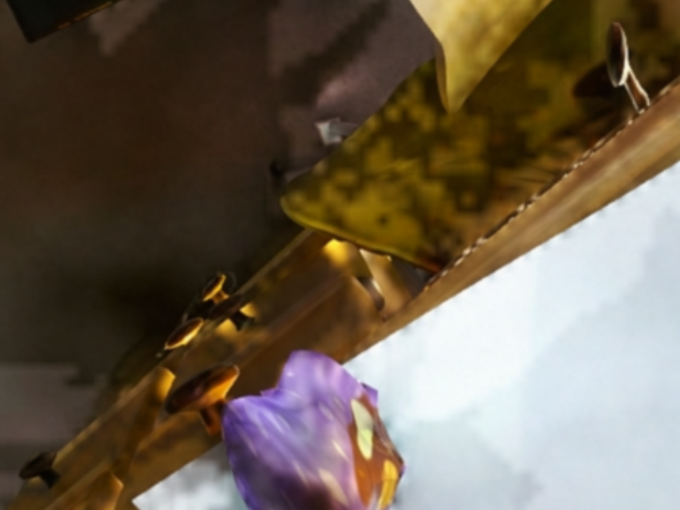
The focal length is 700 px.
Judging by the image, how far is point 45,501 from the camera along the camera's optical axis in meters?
0.454

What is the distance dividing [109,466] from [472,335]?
0.300 meters

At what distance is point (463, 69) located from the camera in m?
0.395

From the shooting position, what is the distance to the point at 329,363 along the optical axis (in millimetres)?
186

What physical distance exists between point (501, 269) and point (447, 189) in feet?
0.987

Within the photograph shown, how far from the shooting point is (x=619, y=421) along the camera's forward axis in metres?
0.204

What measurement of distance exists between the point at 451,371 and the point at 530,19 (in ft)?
1.144

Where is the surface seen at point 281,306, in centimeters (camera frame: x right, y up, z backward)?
(-4.0, -3.6, -46.1)

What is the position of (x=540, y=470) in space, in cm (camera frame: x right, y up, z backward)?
(5.9, -6.5, -20.6)

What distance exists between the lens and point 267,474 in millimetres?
175

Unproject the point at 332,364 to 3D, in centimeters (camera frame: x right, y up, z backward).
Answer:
(-0.2, -3.0, -18.6)

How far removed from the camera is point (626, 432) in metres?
0.205

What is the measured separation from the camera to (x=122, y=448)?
0.424 meters

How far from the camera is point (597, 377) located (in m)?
0.200

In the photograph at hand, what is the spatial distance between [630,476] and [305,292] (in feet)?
0.885

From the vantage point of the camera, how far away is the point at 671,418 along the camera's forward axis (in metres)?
0.205
